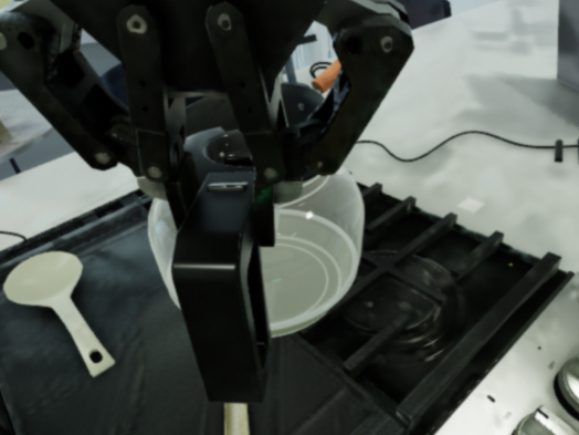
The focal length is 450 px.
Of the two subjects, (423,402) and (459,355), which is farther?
(459,355)

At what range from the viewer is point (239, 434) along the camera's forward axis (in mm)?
345

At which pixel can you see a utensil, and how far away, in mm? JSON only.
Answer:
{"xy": [49, 289], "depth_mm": 533}

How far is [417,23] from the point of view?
1.888m

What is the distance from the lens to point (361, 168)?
731 mm

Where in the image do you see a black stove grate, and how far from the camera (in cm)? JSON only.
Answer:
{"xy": [492, 244], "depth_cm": 49.1}

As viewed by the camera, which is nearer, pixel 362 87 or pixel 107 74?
pixel 362 87

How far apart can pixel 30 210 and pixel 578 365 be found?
0.792 meters

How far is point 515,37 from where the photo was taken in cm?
121.4

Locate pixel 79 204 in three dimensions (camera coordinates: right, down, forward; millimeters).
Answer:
(-350, -22, 764)

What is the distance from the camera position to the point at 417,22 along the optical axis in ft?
6.182

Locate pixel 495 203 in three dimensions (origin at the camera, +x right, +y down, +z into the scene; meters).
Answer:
(0.278, -0.019, 0.603)

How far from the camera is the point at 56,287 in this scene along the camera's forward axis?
536mm

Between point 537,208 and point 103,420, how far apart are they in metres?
0.548

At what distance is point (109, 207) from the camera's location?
2.296 ft

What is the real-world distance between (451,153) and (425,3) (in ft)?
4.226

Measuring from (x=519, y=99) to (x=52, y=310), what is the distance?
0.867m

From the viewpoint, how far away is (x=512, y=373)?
0.383 meters

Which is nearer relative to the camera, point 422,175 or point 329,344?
point 329,344
